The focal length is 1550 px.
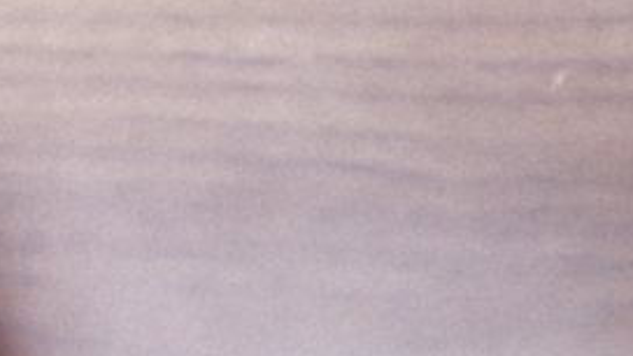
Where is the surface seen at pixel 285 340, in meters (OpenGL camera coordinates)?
(-0.004, -0.023, -0.223)

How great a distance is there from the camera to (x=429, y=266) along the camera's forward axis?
22.1 centimetres

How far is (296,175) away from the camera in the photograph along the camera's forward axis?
0.733 feet

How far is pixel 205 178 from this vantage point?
22.5cm

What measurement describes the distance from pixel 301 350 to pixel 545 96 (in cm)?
5.0

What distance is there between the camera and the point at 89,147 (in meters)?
0.23

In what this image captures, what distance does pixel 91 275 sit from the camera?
22.6 cm

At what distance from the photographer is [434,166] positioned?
0.22 meters

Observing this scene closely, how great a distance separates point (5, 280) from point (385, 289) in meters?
0.05

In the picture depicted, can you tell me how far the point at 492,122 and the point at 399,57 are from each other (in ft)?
0.05

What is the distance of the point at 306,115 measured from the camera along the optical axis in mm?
224

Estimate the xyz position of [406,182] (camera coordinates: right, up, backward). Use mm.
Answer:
(13, -1, -222)

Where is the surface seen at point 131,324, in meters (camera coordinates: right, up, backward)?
(-0.026, -0.021, -0.225)

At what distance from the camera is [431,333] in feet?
0.72

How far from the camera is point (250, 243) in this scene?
22.4cm

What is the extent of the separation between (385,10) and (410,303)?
0.04 metres
